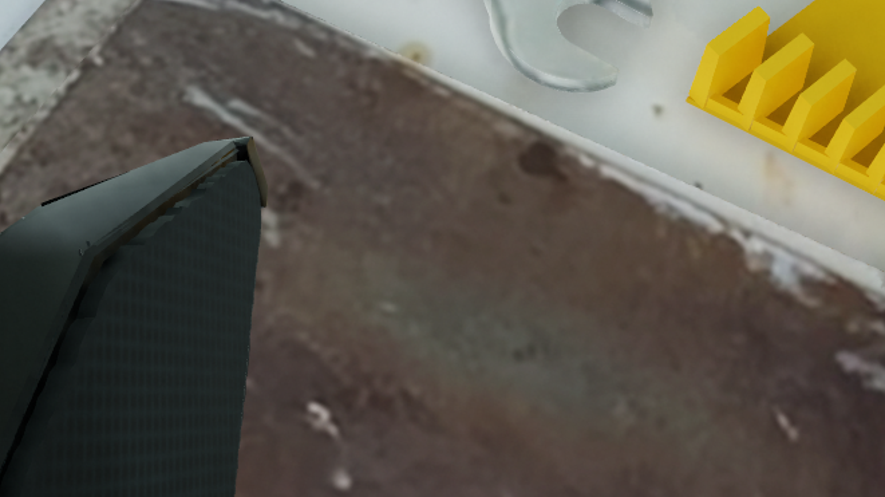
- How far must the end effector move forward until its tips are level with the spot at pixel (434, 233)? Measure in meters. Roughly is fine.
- I'd say 0.14 meters.
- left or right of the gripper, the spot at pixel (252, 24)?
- That's left.
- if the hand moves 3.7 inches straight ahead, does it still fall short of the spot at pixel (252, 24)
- yes
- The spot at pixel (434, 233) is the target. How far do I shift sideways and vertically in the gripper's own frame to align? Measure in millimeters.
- Move the gripper 37 millimeters to the left and 118 millimeters down.
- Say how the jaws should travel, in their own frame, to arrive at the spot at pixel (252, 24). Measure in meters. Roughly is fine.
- The fingertips will meet the spot at pixel (252, 24) after a gripper-frame move of 0.08 meters to the left, 0.09 meters down and 0.18 meters forward.
